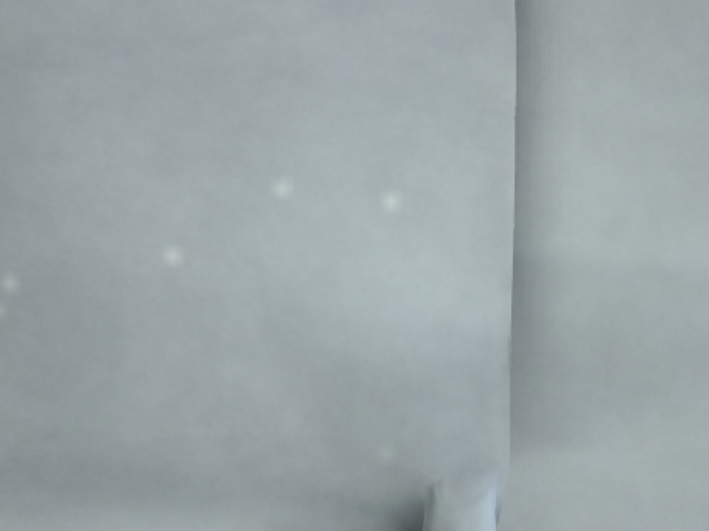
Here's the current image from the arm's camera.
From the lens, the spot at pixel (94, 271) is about 7.9cm away.
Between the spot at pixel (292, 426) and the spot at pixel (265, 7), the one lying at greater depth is the spot at pixel (292, 426).
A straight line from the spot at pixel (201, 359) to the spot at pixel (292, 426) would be 1.5cm long.
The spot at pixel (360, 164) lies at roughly 6.9cm from the camera.
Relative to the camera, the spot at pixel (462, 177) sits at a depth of 6.9cm.
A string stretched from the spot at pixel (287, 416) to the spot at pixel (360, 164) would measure 3.7cm.
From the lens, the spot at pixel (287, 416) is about 8.8cm away.
